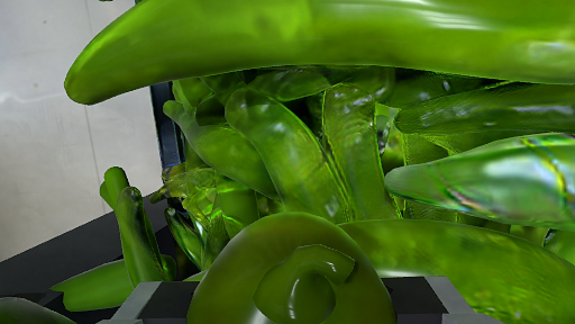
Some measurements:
Operator: Need depth of the spot at pixel (x=493, y=55) from the camera.
Robot: about 12cm
Operator: Need depth of the spot at pixel (x=388, y=104) from the camera.
Robot: about 20cm
Operator: Need depth of the spot at pixel (x=542, y=284) from the camera.
Robot: about 13cm
Operator: Need depth of the green pepper seen at (x=480, y=180) from the camera.
Robot: about 15cm
Operator: Need depth of the spot at pixel (x=350, y=93) from the camera.
Robot: about 20cm
Operator: Need depth of the spot at pixel (x=162, y=248) from the camera.
Robot: about 47cm
Operator: What depth would a depth sensor at the camera report for the spot at pixel (x=371, y=48)?
Robot: about 13cm
